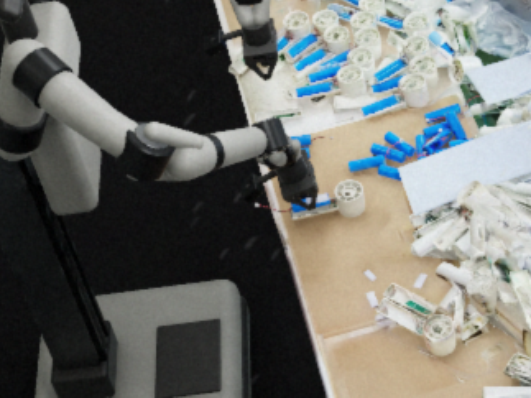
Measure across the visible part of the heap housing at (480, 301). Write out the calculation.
True size ≈ 10.4 cm
Opposite edges: (477, 330), (484, 274)
Size in the image = √((484 - 477)² + (330 - 274)²) = 56 px
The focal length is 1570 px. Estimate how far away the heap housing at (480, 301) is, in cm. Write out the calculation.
Distance from the camera = focal length × true size / size in the image = 1570 × 10.4 / 56 = 291.6 cm
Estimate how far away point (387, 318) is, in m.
2.877
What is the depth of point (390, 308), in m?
2.853
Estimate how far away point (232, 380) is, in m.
3.512
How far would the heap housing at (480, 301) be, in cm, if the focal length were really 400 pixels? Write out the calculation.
Distance from the camera = focal length × true size / size in the image = 400 × 10.4 / 56 = 74.3 cm
